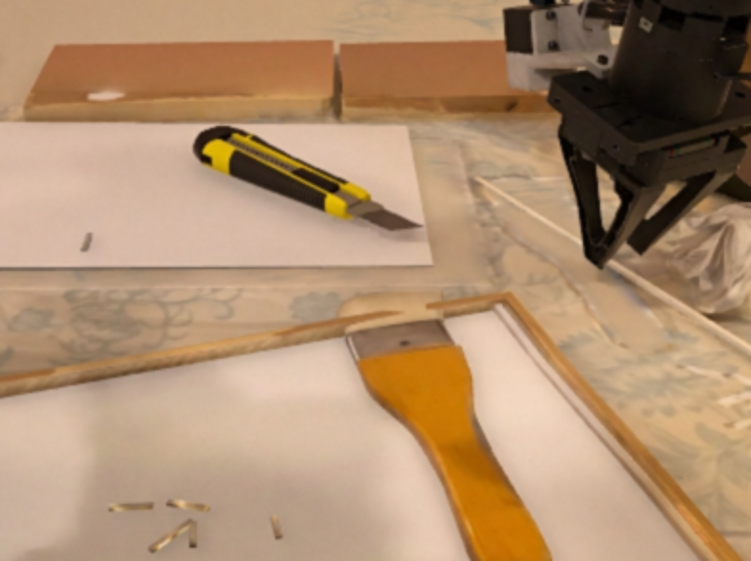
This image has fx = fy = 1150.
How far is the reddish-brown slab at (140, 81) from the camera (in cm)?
81.3
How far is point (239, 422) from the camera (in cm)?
49.1
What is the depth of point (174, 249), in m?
0.637
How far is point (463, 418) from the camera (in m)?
0.492
